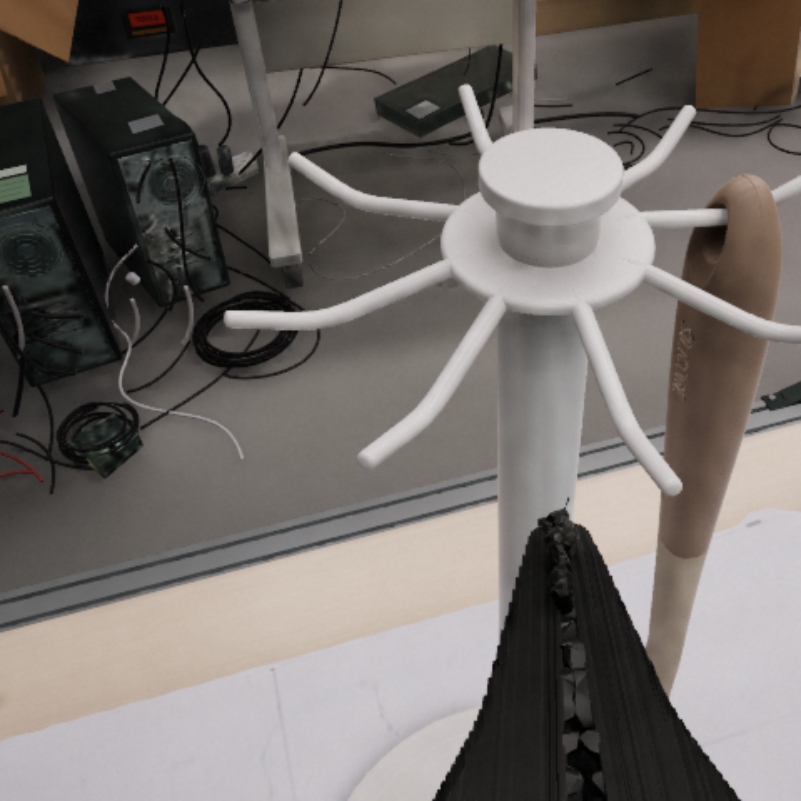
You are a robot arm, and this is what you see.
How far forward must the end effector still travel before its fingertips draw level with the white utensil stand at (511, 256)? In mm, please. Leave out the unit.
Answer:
65
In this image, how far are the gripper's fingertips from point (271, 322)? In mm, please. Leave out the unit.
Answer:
68
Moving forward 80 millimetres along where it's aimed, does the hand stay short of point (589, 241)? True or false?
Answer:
false
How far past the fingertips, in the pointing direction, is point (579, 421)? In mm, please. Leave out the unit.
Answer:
68
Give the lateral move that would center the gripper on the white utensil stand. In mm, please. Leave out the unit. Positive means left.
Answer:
+6
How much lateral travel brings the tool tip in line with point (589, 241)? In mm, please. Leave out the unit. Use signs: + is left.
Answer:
-8
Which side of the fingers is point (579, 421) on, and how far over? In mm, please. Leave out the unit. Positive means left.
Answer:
-9
